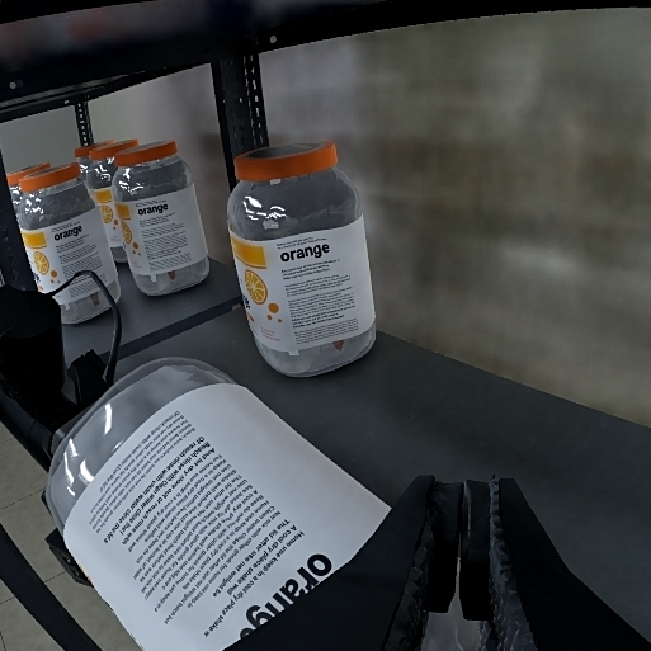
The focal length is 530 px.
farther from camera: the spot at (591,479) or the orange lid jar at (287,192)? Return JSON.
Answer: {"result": "orange lid jar at (287,192)"}
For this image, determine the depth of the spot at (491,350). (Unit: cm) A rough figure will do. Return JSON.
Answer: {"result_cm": 103}
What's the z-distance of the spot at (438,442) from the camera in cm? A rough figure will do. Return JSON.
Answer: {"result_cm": 46}
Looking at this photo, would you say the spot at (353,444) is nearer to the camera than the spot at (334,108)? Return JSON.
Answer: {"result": true}
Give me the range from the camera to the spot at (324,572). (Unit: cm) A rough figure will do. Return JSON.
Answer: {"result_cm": 19}
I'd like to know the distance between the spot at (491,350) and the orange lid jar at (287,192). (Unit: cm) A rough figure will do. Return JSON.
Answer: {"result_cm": 67}
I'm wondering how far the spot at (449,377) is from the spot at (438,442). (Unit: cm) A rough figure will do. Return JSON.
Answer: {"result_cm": 10}
